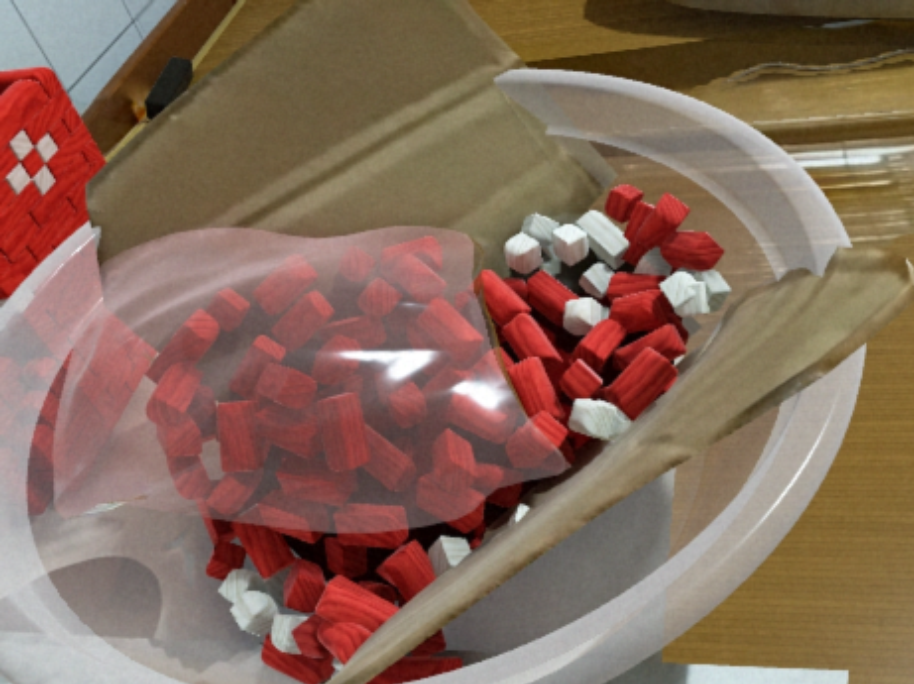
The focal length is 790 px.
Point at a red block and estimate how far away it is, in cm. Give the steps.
Location: (702, 256)
Edges: (660, 248), (723, 253)
Apparent size = sqrt((723 - 660)^2 + (253 - 248)^2) = 63 px
Actual size: about 1.6 cm
Depth = focal length * actual size / apparent size = 790 * 1.6 / 63 = 20.1 cm
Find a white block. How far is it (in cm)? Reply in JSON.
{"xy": [536, 227], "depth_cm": 21.1}
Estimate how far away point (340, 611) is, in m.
0.16
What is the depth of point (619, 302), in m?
0.20
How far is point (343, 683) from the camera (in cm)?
11.9
